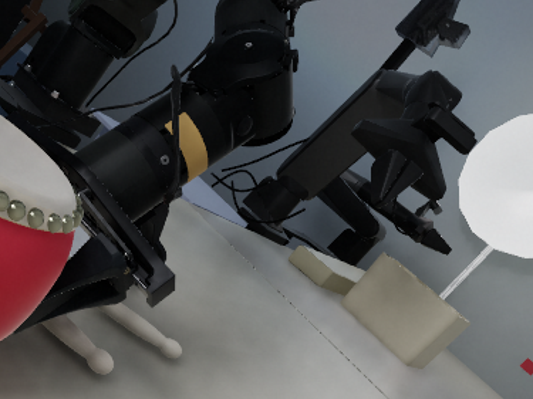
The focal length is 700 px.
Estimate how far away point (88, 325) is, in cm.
52.1
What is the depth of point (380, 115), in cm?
133.3
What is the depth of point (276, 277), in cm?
124.1
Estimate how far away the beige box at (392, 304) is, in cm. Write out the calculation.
Actual size ≈ 23.3 cm
Edge pixels: (361, 278), (444, 349)
Size in pixels = √((444 − 361)² + (349 − 278)²) = 109 px
Distance from the camera = focal length × actual size ÷ size in pixels = 700 × 23.3 ÷ 109 = 149.6 cm
